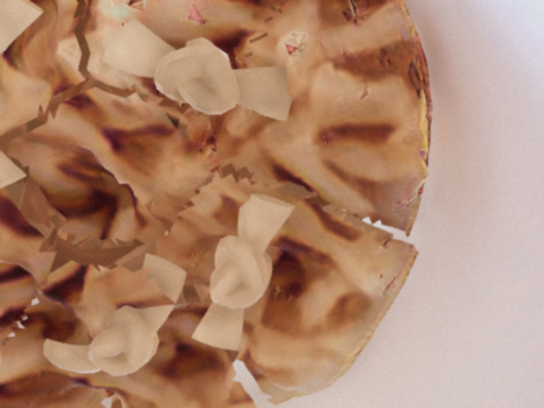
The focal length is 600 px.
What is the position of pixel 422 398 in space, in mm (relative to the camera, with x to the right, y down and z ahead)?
(53, 69, 212)

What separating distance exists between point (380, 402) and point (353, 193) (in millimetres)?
82

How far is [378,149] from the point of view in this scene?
22.8 centimetres

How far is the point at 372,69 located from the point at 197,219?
0.090m

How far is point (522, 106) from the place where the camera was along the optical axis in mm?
169

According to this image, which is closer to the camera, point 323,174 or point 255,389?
point 323,174

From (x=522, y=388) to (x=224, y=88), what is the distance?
0.430ft

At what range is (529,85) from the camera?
0.161 m

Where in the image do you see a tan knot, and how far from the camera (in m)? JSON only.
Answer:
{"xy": [208, 89], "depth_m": 0.209}

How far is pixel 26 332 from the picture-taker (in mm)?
261

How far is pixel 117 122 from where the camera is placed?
230 millimetres

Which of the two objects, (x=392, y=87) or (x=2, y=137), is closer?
(x=392, y=87)

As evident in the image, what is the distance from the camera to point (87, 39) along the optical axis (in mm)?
215

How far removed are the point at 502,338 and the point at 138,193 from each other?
0.465 feet

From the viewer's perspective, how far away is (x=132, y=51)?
0.210 metres

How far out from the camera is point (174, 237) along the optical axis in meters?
0.247

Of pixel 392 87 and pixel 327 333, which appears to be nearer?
pixel 392 87

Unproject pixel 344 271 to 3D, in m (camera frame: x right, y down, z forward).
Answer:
(0.030, 0.028, 0.249)
